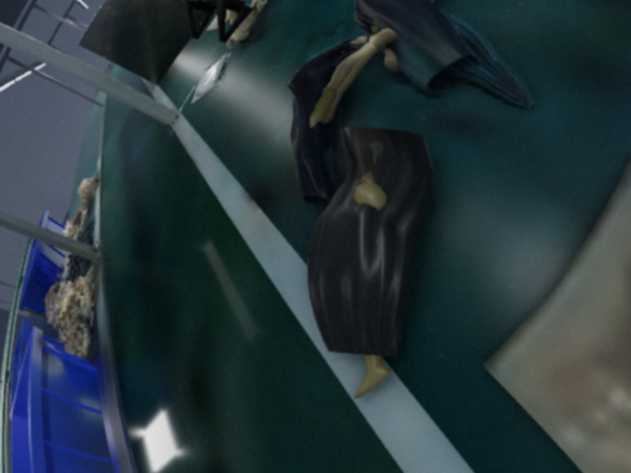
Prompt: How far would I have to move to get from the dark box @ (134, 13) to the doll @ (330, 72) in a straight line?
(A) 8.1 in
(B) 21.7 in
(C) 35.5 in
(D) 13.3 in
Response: C

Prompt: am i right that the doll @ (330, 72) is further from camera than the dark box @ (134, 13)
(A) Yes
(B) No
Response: B

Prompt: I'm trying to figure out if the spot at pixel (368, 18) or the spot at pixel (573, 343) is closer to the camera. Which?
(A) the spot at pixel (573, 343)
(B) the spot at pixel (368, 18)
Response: A

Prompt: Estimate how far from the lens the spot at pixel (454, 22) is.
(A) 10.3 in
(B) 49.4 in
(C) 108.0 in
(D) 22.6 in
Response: A

